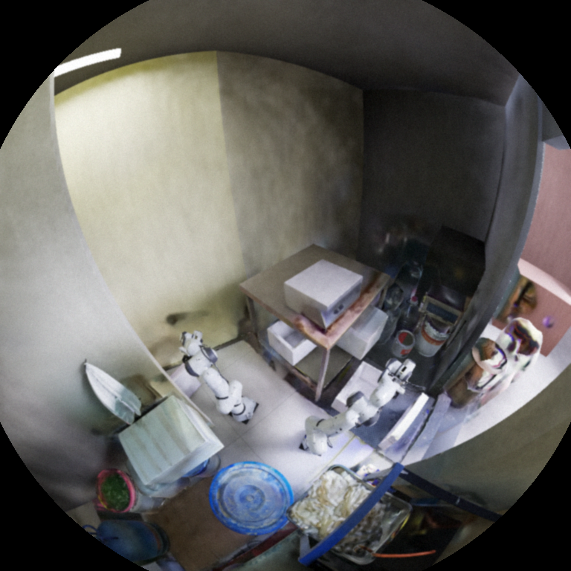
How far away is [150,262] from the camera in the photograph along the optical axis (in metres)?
1.307

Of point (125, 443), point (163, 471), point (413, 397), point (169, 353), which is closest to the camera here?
point (163, 471)

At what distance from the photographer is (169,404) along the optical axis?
889 mm

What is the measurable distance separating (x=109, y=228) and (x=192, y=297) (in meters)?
0.827

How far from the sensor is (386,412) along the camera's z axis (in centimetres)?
138.6

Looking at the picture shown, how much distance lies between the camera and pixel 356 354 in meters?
1.630

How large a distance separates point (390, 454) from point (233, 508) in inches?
43.73

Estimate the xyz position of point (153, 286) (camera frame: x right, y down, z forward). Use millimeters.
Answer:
(-968, 8, 1399)

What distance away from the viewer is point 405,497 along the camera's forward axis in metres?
0.451

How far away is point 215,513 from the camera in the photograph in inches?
24.40

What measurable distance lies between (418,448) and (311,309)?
1.355 metres

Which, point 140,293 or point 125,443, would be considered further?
point 140,293

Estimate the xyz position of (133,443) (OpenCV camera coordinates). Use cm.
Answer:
(-76.3, 79.3, 69.8)

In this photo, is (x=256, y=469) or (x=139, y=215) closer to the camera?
(x=256, y=469)

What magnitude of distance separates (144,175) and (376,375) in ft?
7.027

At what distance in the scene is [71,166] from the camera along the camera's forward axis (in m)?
0.696

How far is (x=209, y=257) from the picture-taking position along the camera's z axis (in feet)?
5.020
